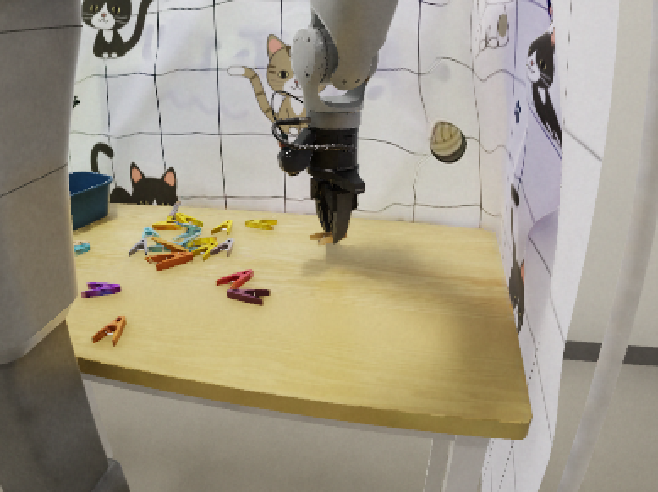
* **the point at (161, 137) camera depth:** 38 inches
* **the point at (131, 88) z-depth:** 36 inches
* **dist the point at (168, 90) to the point at (386, 168):** 16 inches
